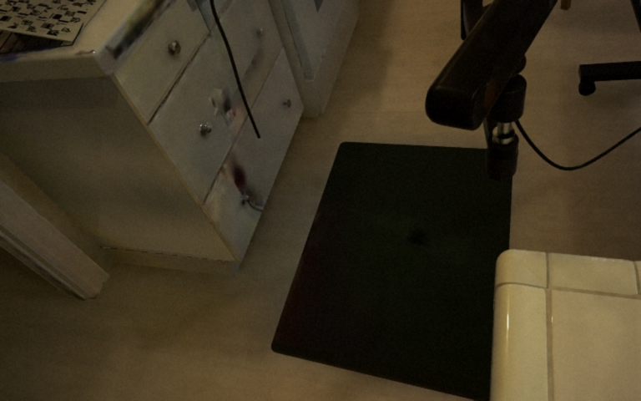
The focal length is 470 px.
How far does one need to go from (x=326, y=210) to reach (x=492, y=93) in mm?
1449

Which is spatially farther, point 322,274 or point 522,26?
point 322,274

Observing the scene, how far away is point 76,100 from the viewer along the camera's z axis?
3.644ft

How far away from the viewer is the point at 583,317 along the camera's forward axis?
39.2cm

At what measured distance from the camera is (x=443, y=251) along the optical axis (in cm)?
151.8

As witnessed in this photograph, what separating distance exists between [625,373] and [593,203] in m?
1.319

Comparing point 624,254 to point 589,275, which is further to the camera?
point 624,254

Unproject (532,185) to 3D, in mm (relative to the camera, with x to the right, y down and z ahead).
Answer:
(717, -52, 1605)

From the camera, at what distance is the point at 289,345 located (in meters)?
1.441

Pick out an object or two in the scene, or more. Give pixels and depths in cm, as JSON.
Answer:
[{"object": "chequered board", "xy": [65, 17], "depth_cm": 101.9}]

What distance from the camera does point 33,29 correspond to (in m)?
0.980

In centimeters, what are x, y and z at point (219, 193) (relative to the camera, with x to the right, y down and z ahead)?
(-30.0, -2.1, 140.3)

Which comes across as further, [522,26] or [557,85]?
[557,85]

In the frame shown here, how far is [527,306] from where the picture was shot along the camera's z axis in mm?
407

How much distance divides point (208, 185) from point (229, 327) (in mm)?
491

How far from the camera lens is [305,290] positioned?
155.0cm

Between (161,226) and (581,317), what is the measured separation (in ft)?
4.363

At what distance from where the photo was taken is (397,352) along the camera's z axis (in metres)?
1.350
